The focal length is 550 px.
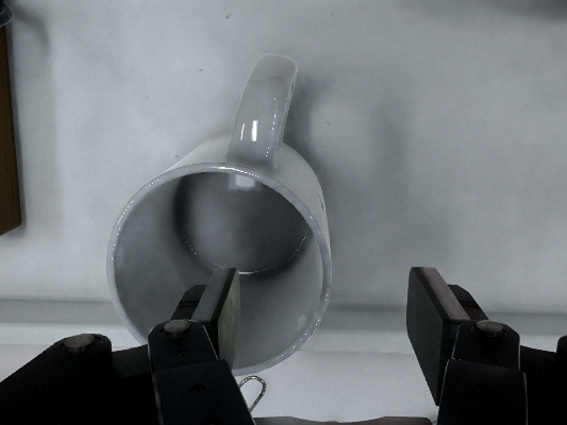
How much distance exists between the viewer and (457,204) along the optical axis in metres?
0.283

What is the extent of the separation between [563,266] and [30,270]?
288mm

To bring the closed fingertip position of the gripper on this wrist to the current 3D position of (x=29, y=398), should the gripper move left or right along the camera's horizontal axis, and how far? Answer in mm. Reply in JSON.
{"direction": "left", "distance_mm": 55}

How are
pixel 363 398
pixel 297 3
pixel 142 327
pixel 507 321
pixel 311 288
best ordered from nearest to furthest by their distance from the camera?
pixel 142 327
pixel 311 288
pixel 297 3
pixel 507 321
pixel 363 398

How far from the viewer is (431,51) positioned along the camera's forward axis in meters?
0.266

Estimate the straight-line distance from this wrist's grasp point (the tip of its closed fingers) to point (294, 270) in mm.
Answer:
113

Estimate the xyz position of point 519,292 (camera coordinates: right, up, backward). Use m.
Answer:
(0.129, -0.044, -0.293)

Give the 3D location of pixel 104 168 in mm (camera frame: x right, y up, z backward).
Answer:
(-93, 23, -286)

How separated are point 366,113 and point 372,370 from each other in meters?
0.148

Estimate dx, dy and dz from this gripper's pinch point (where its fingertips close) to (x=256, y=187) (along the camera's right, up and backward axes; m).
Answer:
(-0.025, 0.037, -0.115)

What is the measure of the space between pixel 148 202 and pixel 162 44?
9.7 cm

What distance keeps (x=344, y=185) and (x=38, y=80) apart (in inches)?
6.39

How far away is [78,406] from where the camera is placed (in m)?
0.105

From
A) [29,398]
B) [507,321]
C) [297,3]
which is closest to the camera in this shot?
[29,398]

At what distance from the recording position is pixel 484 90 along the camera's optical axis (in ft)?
0.882

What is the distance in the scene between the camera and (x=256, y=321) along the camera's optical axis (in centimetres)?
24.0

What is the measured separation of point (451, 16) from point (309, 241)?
131 millimetres

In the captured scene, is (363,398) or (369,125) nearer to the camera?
(369,125)

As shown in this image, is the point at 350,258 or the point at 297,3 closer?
the point at 297,3

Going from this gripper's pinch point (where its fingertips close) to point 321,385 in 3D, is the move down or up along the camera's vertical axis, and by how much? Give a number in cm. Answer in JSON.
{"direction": "down", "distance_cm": 7.7}

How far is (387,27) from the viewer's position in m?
0.264

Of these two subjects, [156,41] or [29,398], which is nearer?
[29,398]

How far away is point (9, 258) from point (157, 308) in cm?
12.5

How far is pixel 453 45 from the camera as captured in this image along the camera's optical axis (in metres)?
0.264

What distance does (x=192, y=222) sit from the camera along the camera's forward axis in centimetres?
28.3

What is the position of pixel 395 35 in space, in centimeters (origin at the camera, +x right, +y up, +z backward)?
(5.4, 8.6, -26.5)

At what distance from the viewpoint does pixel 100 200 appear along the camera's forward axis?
0.291 m
